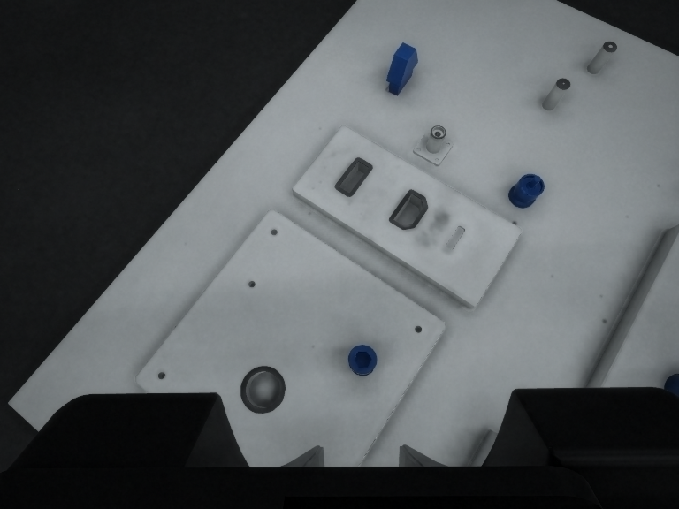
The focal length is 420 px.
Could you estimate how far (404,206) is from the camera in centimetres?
23.3

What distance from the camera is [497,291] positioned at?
0.720ft

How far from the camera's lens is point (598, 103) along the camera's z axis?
25.1 cm

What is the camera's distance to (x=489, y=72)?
0.26m

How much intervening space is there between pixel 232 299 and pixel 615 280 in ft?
0.66

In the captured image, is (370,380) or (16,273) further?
(16,273)

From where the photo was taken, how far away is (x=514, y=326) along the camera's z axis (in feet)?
0.70

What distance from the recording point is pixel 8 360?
22.3cm

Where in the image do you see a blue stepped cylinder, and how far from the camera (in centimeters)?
[527, 186], 22.1 centimeters

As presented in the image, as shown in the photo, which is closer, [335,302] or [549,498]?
[549,498]

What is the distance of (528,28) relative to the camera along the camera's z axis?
269mm

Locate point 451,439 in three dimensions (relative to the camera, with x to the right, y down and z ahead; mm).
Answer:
(53, 88, 199)

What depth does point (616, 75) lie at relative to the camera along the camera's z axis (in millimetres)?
256

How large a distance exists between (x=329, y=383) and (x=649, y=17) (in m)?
0.31

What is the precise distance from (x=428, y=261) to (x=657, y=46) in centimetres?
20.8

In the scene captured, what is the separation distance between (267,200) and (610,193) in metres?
0.19

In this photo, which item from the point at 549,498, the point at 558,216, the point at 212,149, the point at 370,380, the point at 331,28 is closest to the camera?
the point at 549,498

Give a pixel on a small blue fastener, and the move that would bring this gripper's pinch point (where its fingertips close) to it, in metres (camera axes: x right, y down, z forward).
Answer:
(359,356), offset (0.001, -0.027, 0.038)

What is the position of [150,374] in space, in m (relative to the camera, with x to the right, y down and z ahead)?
(-0.092, 0.059, 0.204)

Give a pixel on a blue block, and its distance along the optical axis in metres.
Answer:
[400, 67], 0.238 metres
